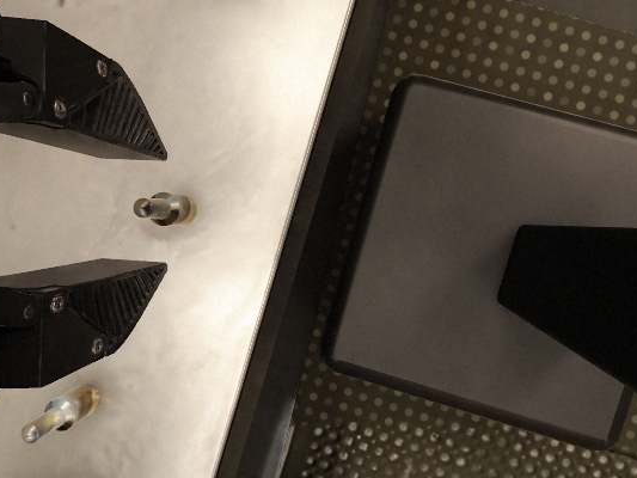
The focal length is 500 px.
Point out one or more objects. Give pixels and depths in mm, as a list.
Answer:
- stepped metal cylinder (148, 208): 200 mm

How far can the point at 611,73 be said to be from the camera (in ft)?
3.414

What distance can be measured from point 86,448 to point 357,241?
2.256 ft

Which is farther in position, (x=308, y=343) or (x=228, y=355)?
(x=308, y=343)

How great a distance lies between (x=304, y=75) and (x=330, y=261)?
89.5cm

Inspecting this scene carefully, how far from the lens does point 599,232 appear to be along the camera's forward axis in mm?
560

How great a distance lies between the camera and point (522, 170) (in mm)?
864

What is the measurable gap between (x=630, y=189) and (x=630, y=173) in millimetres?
27

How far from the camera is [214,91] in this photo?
239 millimetres

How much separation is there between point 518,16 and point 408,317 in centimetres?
69.2

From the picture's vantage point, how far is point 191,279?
0.799 ft

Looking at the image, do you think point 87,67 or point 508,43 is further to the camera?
point 508,43

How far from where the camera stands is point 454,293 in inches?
34.81

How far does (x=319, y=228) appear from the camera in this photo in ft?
3.709

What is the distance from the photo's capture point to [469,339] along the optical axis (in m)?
0.885

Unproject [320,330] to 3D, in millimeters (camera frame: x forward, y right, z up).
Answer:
(1128, 6, -208)

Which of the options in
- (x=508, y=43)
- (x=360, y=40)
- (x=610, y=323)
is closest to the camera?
(x=360, y=40)

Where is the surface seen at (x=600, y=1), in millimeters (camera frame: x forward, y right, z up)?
(1048, 602, 506)
